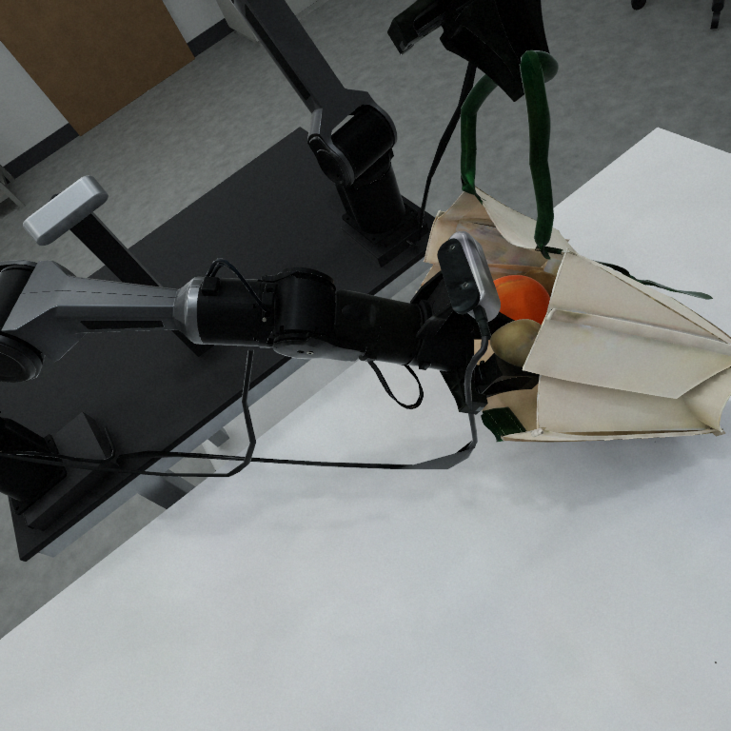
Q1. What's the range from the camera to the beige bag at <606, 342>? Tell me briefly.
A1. Around 47.7 cm.

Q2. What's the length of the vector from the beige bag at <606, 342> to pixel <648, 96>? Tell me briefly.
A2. Around 200.6 cm.

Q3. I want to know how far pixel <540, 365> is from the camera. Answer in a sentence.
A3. I'd estimate 47.6 cm.

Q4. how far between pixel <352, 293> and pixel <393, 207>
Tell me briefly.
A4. Somewhere around 32.8 cm.

